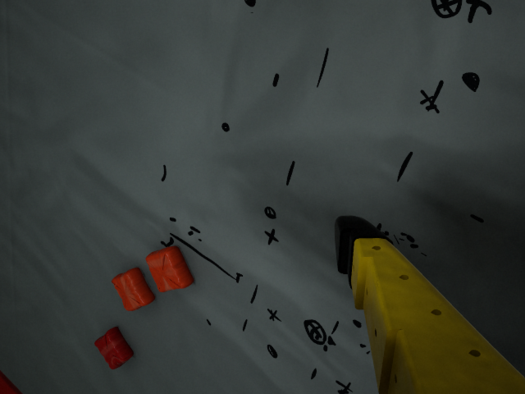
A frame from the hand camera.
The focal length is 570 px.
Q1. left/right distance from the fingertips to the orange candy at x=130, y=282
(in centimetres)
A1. 7.2 centimetres to the left

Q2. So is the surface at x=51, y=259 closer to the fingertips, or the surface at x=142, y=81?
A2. The surface at x=142, y=81

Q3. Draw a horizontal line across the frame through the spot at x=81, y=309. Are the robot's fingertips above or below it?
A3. Above

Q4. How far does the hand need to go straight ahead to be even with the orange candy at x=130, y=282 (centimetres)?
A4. Roughly 11.4 centimetres

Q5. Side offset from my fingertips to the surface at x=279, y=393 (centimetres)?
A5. 0.5 centimetres to the right

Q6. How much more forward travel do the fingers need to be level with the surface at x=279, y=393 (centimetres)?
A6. Roughly 6.2 centimetres

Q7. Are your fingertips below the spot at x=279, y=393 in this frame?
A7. No

